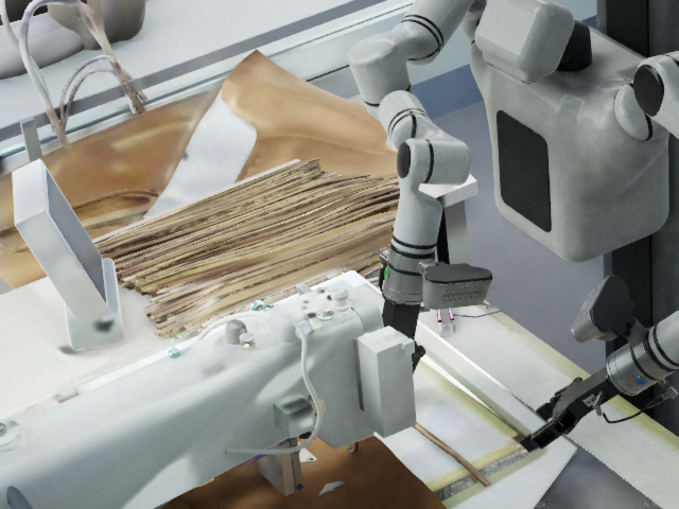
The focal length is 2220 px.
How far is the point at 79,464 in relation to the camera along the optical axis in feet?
8.135

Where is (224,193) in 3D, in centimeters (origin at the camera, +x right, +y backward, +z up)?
(-17.8, -343.3, 9.4)

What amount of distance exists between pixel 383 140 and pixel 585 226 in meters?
0.798

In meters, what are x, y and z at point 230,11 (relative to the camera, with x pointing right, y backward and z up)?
(-0.198, -4.041, 0.444)

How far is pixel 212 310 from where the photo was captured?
3.181 meters

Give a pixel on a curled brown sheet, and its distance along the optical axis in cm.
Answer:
(284, 92), 368.9 cm

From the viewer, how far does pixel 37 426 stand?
251.8cm

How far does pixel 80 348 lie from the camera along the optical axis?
3150mm

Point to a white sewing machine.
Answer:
[162, 449]

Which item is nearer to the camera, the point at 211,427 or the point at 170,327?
the point at 211,427

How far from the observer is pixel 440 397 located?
9.629ft

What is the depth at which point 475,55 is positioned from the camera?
3084mm

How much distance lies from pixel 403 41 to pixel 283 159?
739 mm

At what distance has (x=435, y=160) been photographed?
9.116ft

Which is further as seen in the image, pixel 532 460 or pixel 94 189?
pixel 94 189

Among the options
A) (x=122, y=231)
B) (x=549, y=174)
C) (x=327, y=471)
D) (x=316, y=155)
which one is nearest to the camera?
(x=327, y=471)

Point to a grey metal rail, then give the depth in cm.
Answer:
[265,35], 376.1 cm

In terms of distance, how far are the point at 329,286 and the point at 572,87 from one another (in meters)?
0.470

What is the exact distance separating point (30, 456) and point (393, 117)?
2.295ft

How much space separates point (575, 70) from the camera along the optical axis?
9.712ft

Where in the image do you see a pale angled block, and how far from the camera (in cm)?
[42,204], 303.3 cm
